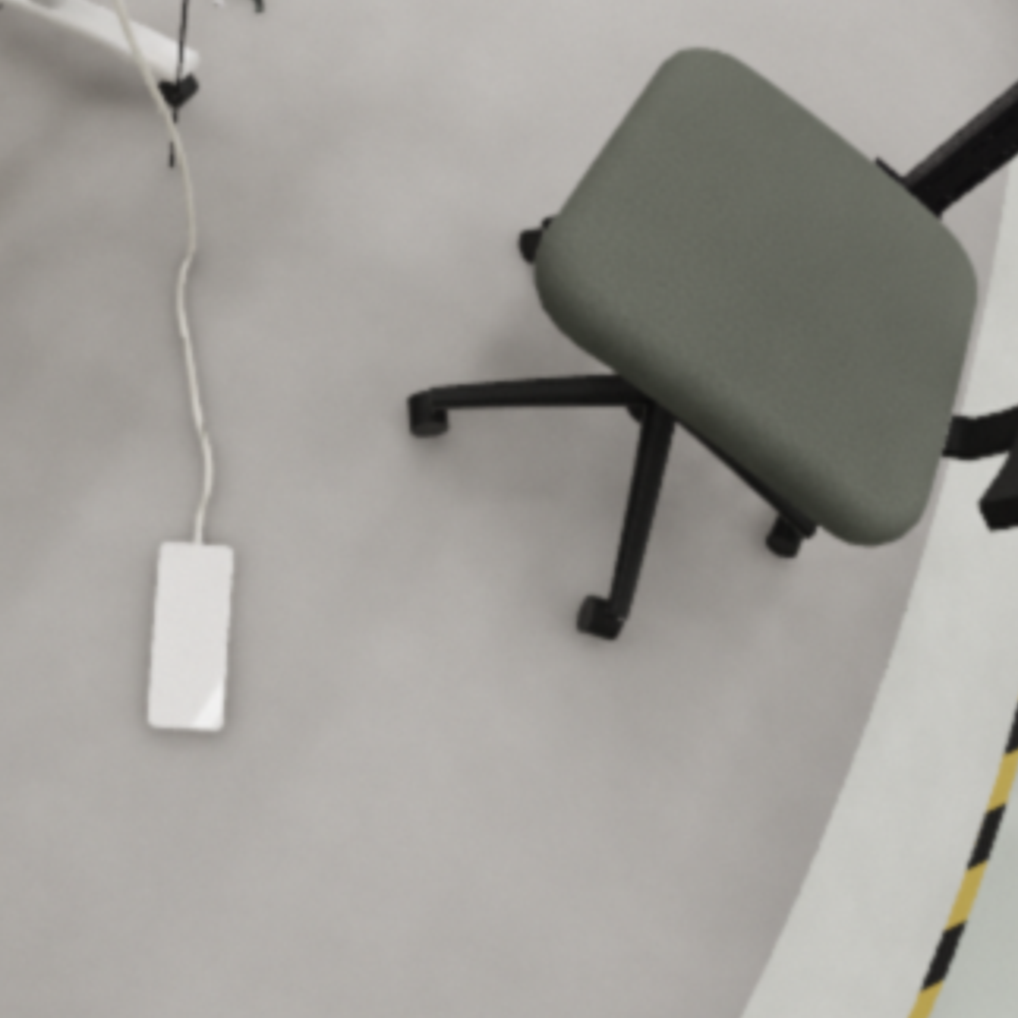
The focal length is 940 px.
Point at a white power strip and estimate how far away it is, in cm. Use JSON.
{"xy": [178, 635], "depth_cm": 104.5}
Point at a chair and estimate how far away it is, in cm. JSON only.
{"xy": [827, 367], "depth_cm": 79.6}
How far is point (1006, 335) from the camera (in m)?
1.542
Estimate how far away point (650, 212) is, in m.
0.777
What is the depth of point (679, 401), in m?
0.782
